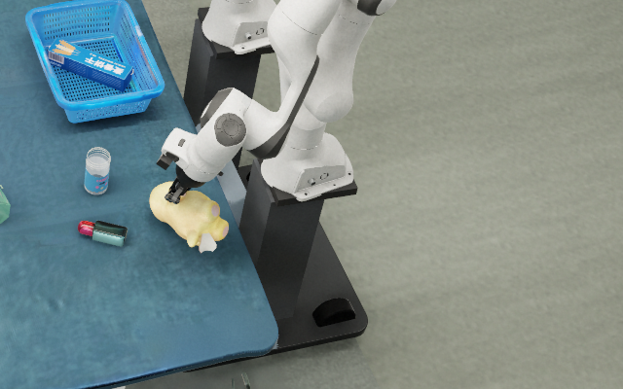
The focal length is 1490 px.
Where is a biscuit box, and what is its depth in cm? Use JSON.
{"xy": [90, 70], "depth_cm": 366.4}
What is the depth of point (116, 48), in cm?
377.6
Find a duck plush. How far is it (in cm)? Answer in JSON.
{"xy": [203, 227], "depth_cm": 331.3}
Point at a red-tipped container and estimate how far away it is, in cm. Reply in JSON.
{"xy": [100, 228], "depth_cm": 334.9}
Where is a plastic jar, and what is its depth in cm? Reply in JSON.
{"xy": [101, 167], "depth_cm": 339.5}
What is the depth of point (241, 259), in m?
3.406
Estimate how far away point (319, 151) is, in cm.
348.6
